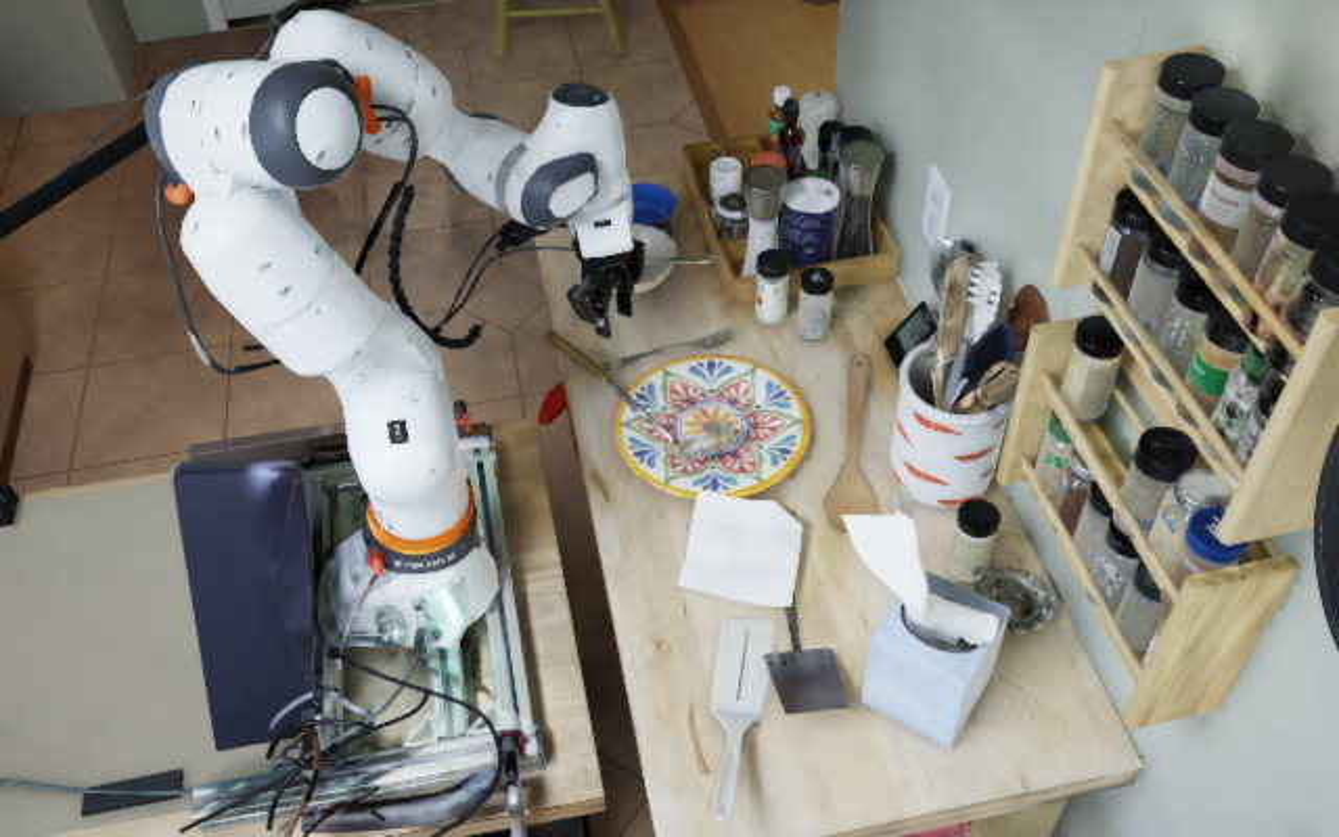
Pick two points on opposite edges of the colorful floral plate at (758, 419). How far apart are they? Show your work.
True size ≈ 26.7 cm
Opposite edges: (615, 430), (809, 421)
Size in pixels = √((809 − 615)² + (430 − 421)²) = 194 px
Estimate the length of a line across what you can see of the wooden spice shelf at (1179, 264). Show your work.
True size ≈ 38.1 cm
Opposite edges: (1096, 96), (1309, 529)
Size in pixels = √((1309 − 1096)² + (529 − 96)²) = 483 px
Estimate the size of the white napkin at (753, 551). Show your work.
True size ≈ 14.3 cm
Opposite edges: (688, 541), (799, 558)
Size in pixels = √((799 − 688)² + (558 − 541)²) = 112 px
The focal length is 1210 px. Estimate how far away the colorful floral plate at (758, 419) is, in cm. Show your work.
Depth = focal length × true size ÷ size in pixels = 1210 × 26.7 ÷ 194 = 166.5 cm
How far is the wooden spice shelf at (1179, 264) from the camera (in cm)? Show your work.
Depth = focal length × true size ÷ size in pixels = 1210 × 38.1 ÷ 483 = 95.4 cm
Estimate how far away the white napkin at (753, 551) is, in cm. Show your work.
Depth = focal length × true size ÷ size in pixels = 1210 × 14.3 ÷ 112 = 154.5 cm
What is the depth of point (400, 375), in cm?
122.3
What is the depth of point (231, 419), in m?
2.983
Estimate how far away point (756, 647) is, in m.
1.429
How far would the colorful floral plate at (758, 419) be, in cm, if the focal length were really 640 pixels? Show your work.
Depth = focal length × true size ÷ size in pixels = 640 × 26.7 ÷ 194 = 88.1 cm
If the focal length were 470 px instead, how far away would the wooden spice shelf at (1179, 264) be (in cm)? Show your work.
Depth = focal length × true size ÷ size in pixels = 470 × 38.1 ÷ 483 = 37.1 cm
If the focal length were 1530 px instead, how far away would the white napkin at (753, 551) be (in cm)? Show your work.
Depth = focal length × true size ÷ size in pixels = 1530 × 14.3 ÷ 112 = 195.3 cm
